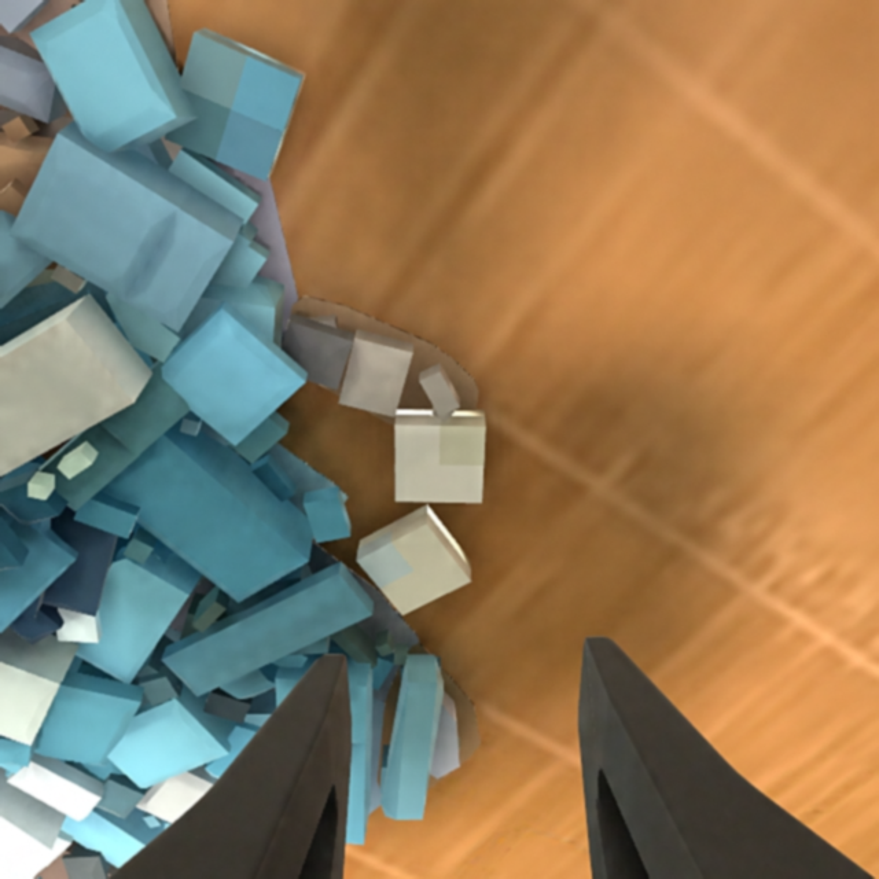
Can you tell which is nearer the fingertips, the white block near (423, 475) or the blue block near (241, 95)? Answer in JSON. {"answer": "white block"}
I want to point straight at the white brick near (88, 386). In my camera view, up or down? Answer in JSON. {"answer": "up"}
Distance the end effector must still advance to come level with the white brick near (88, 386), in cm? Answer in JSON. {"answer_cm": 3.2}
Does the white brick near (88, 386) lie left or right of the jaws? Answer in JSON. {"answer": "left"}
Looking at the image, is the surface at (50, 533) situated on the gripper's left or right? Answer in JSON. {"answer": "left"}
